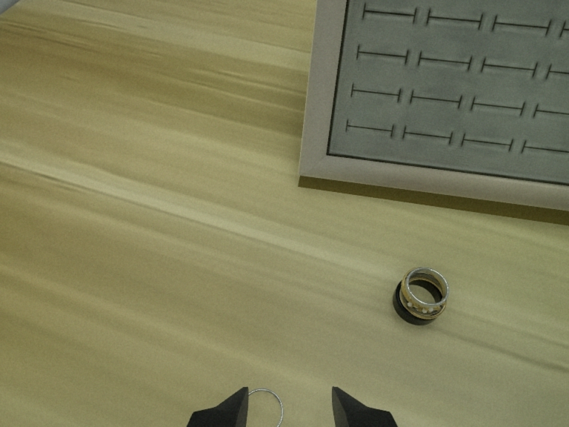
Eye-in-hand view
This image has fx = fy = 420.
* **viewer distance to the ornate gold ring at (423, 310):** 0.191 m.
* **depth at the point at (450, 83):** 0.214 m.
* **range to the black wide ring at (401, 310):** 0.200 m.
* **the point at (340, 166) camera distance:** 0.235 m.
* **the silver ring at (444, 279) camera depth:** 0.195 m.
